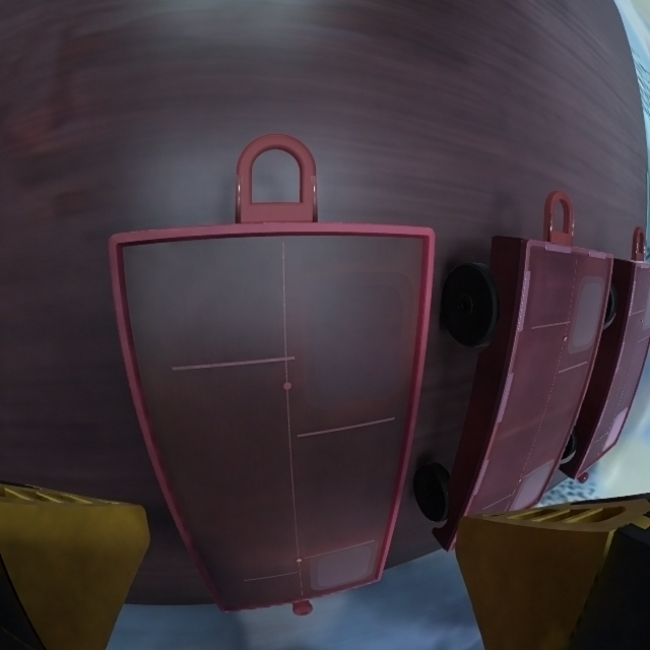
Query: You're trying to reach the surface at 548,289. Move left or right?
Result: right
Query: Before grasping the surface at 448,549, what lateral and vertical alignment move is needed?
Result: right: 7 centimeters and down: 4 centimeters
Query: how much to nudge the hand left or right for the surface at 596,245
Result: right: 19 centimeters
Query: How far ahead of your fingertips is the surface at 596,245, counting only the way the gripper faces?
Result: about 7 centimeters
Query: Along the gripper's forward direction, how far do the fingertips have left to the surface at 448,549?
Result: about 5 centimeters
Query: How far is the surface at 548,289 displaced vertically from the end effector's aim, in the end effector frame?
Result: up: 8 centimeters
